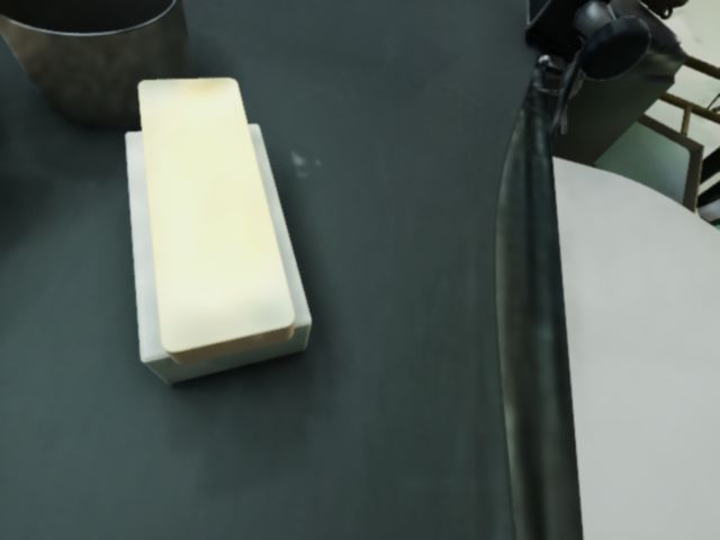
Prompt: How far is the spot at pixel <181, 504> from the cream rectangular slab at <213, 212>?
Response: 2.7 inches

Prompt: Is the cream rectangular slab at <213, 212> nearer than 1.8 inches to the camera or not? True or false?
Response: False

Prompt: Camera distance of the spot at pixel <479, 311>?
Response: 5.0 inches

